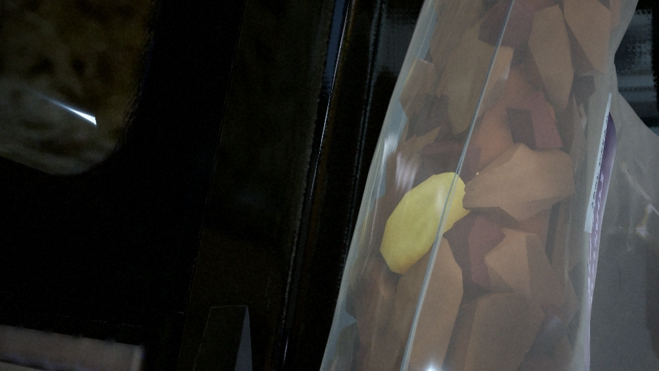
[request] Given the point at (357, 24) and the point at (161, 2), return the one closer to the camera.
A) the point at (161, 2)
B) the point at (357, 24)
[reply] B
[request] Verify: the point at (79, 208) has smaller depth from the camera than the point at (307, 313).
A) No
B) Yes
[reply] A
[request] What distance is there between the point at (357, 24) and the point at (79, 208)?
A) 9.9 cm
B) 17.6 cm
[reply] A
